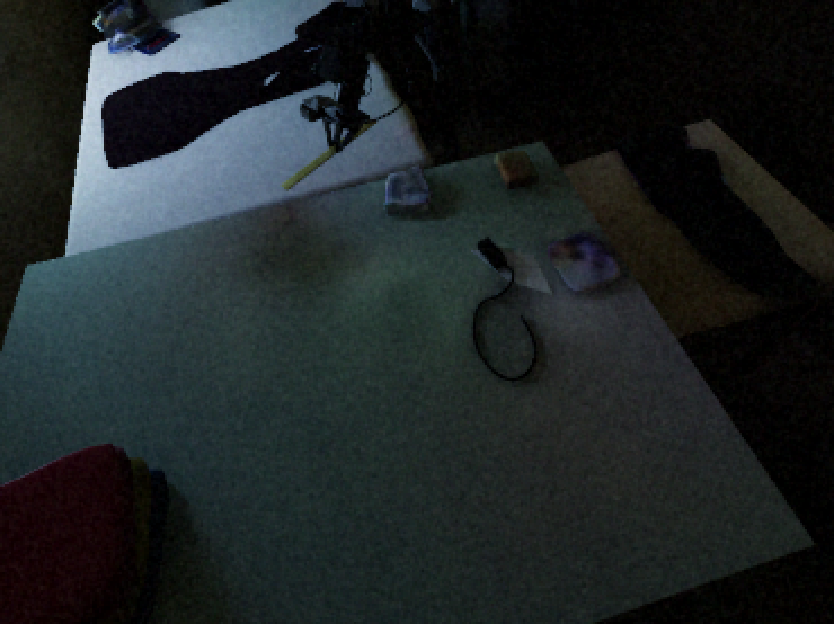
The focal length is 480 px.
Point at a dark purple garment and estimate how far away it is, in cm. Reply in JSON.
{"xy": [149, 104], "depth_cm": 146.9}
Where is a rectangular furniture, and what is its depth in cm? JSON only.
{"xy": [697, 305], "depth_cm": 106.5}
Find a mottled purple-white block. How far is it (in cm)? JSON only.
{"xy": [596, 269], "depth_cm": 93.4}
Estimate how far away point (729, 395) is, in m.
1.59
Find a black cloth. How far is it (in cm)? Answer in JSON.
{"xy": [747, 255], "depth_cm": 108.7}
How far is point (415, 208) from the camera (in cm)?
107.5
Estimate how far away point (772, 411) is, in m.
1.54
